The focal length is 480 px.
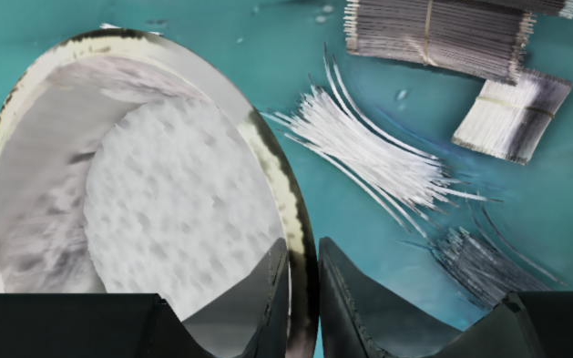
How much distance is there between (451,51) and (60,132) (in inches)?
7.00

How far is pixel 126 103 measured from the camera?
175mm

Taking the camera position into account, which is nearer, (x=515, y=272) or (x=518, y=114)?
(x=518, y=114)

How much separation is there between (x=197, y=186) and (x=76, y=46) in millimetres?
58

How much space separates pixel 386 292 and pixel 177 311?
0.118 m

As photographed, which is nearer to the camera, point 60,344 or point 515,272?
point 60,344

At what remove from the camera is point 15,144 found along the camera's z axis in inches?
6.84

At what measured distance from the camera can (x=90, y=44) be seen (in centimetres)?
14.3

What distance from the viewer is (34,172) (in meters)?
0.183

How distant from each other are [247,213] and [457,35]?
0.457 feet

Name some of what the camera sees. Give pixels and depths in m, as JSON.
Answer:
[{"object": "round whitish-grey container", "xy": [50, 203], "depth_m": 0.192}]

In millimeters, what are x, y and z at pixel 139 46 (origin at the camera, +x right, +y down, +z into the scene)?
(-40, -36, 134)

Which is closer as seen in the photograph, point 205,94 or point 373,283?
point 373,283

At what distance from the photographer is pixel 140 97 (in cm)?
17.2

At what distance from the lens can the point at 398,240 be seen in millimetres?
316

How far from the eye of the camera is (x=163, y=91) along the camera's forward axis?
165 millimetres

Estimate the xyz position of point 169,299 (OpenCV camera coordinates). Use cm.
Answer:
(-4.4, 4.5, 18.5)

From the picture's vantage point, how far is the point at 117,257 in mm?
193
